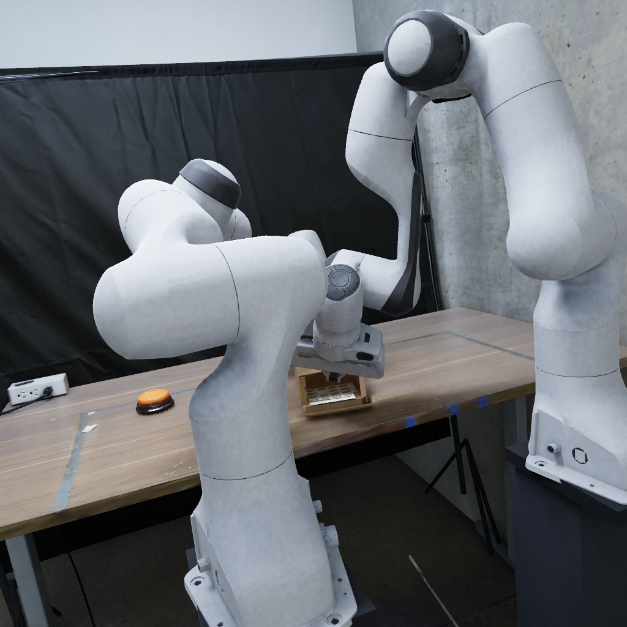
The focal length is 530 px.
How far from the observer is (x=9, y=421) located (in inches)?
51.00

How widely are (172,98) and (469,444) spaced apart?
62.18 inches

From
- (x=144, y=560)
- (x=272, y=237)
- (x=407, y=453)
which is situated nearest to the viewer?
(x=272, y=237)

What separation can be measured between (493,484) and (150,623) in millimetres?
1278

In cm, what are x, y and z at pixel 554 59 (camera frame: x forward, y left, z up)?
(133.7, -61.2, 64.6)

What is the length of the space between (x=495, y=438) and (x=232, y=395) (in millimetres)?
1527

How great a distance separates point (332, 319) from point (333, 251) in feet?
2.897

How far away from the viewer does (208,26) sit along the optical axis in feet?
6.960

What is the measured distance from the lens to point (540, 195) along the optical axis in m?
0.664

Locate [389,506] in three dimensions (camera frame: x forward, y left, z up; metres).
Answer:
(2.259, -0.324, -0.826)

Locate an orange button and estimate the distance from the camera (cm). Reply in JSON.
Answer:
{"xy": [156, 401], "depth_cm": 122.3}

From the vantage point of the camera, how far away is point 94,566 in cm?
210.4

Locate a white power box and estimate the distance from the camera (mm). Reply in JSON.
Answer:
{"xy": [45, 391], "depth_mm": 1411}

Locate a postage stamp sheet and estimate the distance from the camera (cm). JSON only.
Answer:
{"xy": [337, 391], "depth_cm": 119.5}

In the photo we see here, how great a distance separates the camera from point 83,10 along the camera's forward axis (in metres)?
1.970

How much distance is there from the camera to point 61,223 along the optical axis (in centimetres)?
144.4

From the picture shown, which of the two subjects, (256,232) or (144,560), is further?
(144,560)

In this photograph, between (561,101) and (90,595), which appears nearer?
(561,101)

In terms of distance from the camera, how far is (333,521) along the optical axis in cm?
220.0

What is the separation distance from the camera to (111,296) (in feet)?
1.611
